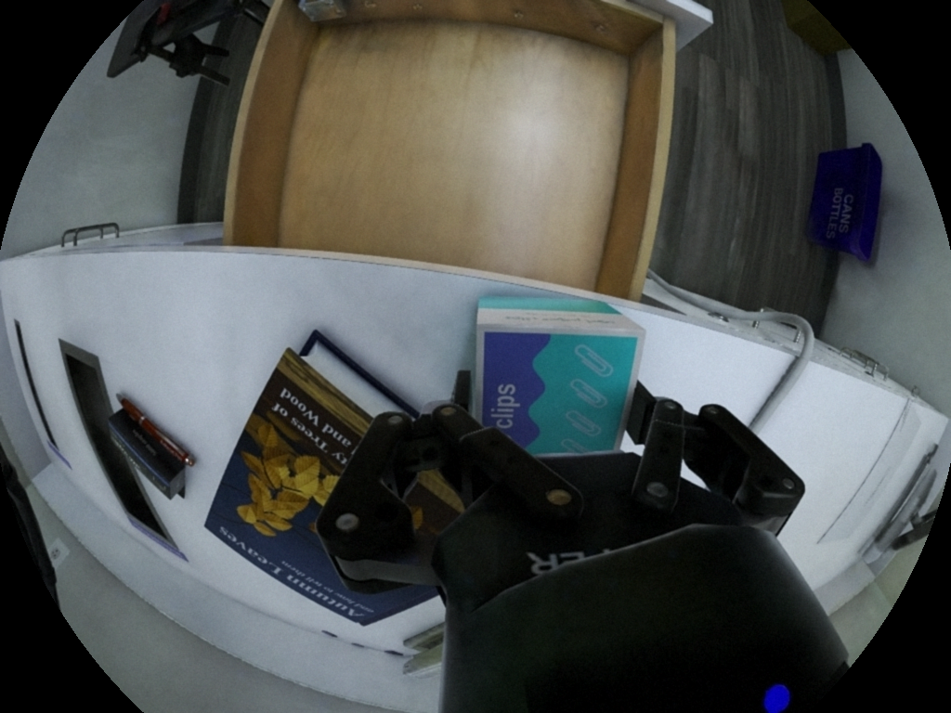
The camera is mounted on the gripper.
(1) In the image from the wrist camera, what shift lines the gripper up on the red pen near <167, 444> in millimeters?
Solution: left 339 mm, down 89 mm
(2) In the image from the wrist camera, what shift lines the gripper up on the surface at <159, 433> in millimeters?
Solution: left 351 mm, down 79 mm
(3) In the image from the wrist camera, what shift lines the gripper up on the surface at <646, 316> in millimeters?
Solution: right 67 mm, up 30 mm
